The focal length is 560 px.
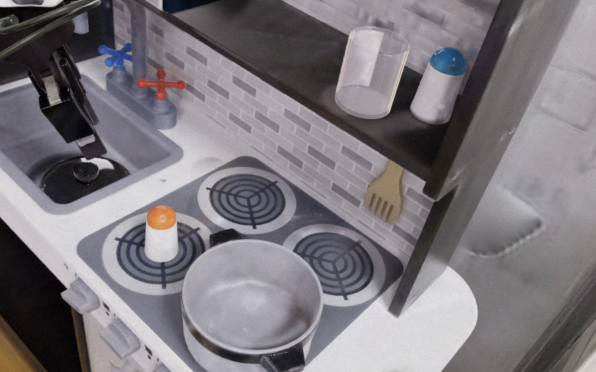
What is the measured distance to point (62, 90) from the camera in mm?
483

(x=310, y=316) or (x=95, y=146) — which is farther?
(x=95, y=146)

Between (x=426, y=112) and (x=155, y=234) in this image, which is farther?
(x=155, y=234)

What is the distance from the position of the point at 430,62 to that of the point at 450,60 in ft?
0.06

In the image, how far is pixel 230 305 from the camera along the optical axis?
21.60 inches

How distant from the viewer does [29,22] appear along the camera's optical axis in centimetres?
38.0

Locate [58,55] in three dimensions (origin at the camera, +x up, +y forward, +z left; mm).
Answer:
(122, 523, 223)

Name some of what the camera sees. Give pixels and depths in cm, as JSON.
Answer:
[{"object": "clear container", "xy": [371, 45], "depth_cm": 46.4}, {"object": "grey pot", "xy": [238, 284], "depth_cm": 56.7}, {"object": "wooden spatula", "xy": [390, 201], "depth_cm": 61.4}, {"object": "white shaker", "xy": [432, 101], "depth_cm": 45.4}]

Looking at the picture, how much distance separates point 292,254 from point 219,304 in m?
0.09

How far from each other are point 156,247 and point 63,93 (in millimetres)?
175

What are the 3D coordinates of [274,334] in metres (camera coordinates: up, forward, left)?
(-0.141, 0.531, 0.023)

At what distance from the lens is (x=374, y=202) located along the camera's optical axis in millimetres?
631

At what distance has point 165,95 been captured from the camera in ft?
2.31

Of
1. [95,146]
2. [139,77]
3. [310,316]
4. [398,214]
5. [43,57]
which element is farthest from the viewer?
[139,77]

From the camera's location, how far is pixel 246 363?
45.9 cm

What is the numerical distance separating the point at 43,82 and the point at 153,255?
19.6 cm

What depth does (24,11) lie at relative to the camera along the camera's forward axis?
17.62 inches

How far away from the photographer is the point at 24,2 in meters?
0.42
